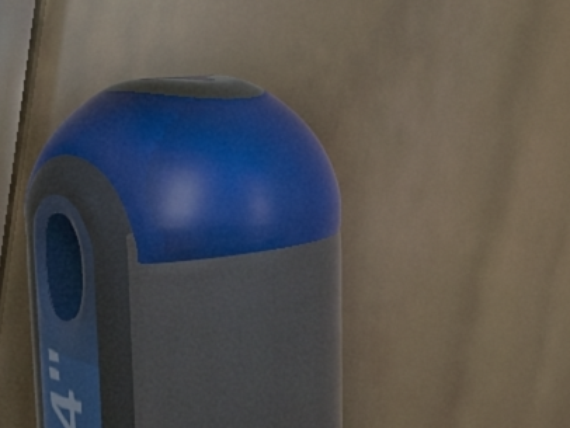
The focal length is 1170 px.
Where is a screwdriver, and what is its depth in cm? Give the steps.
Pixel: (214, 399)
Edges: (31, 331), (341, 329)
Apparent span = √((341 - 31)² + (331 - 329)²) = 310 px
Actual span ≈ 3.2 cm
Depth = focal length · actual span / apparent span = 1170 · 3.2 / 310 = 12.1 cm
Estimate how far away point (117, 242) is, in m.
0.111
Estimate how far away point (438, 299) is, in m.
0.148
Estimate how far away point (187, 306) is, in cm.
11.1
